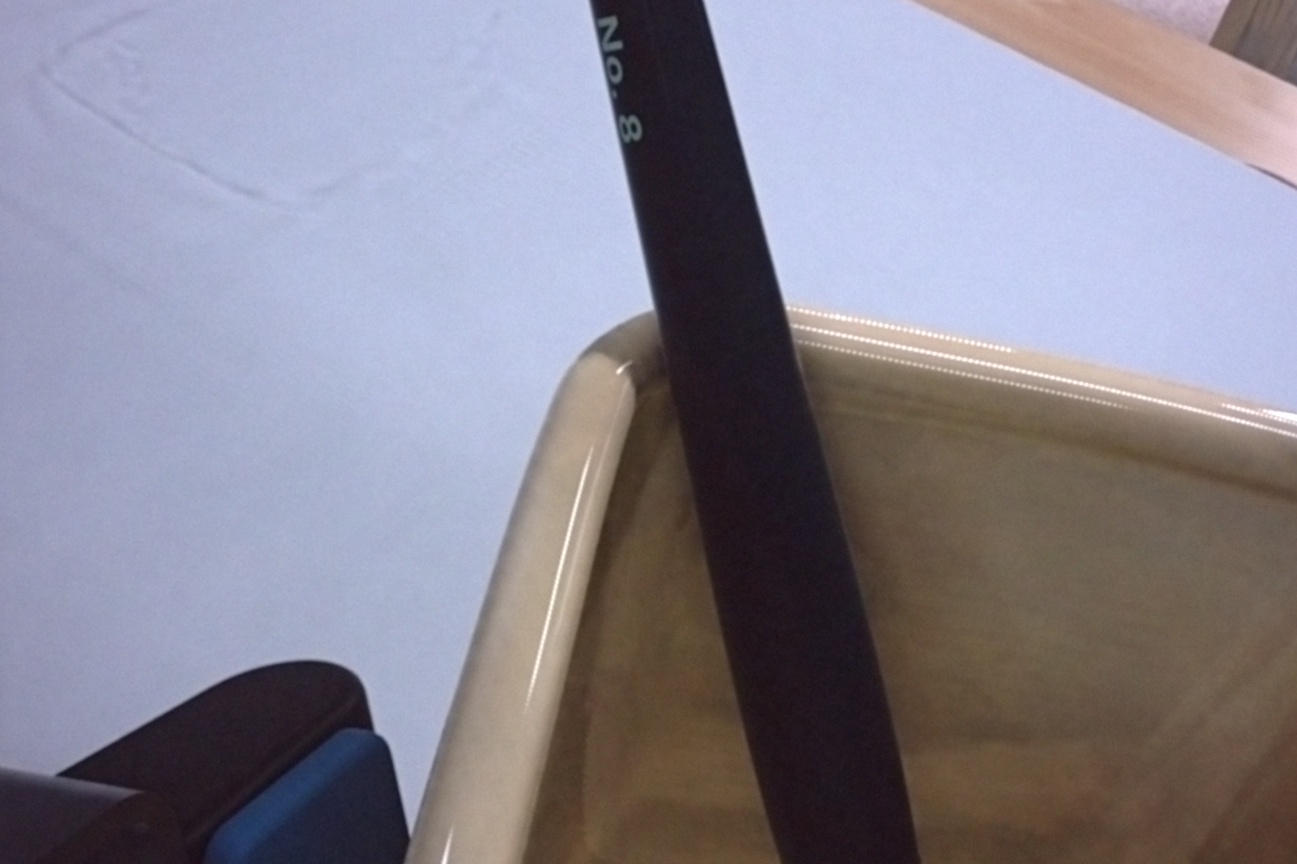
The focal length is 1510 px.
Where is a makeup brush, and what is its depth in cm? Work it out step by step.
Position in the image: (695, 153)
Opposite edges: (680, 441), (813, 410)
Size in pixels = √((813 − 680)² + (441 − 410)²) = 137 px
Physical size ≈ 1.1 cm
Distance from the camera = focal length × physical size ÷ size in pixels = 1510 × 1.1 ÷ 137 = 12.1 cm
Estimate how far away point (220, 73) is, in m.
0.332
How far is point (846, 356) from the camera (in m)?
0.126
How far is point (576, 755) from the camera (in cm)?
16.4
